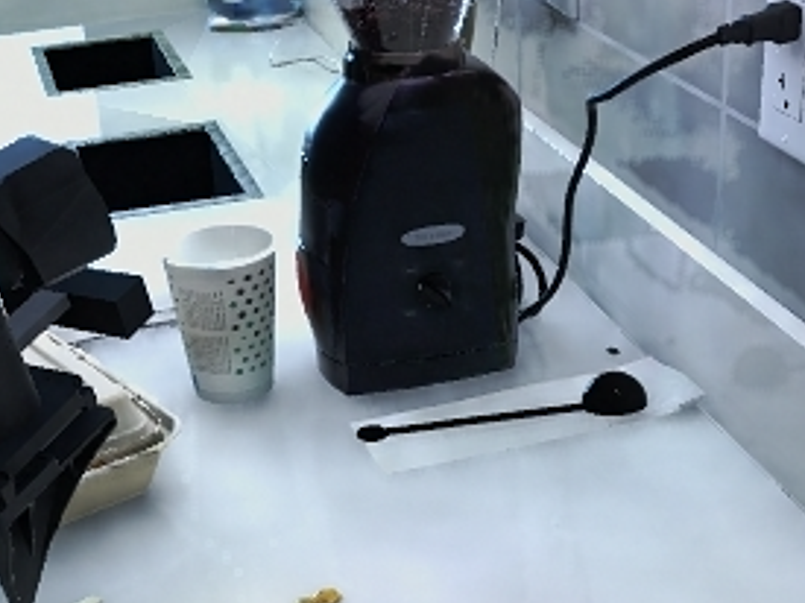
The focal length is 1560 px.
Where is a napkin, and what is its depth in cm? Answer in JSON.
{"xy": [414, 449], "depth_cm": 107.1}
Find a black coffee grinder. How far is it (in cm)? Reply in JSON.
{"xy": [431, 118], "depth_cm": 104.3}
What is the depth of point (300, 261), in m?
1.14
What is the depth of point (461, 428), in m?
1.09
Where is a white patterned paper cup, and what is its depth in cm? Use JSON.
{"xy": [235, 338], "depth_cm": 112.3}
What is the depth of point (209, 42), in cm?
212.1
